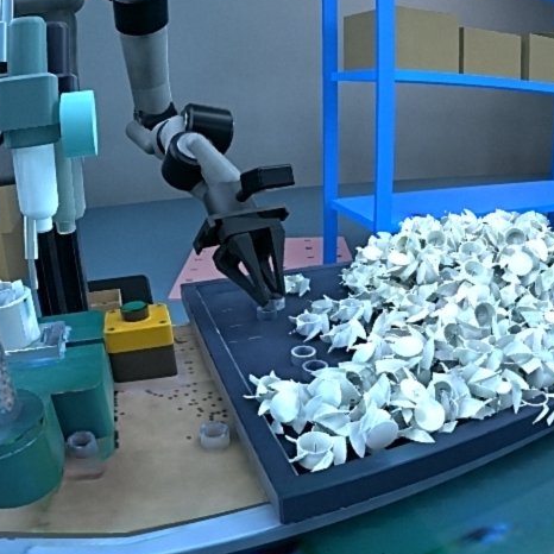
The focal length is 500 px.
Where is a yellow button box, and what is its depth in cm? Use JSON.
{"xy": [137, 358], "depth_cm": 46.7}
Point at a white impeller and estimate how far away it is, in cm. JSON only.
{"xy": [314, 457], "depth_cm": 32.2}
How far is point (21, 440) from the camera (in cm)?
28.9
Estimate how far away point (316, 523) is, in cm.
31.3
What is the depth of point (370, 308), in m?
0.537
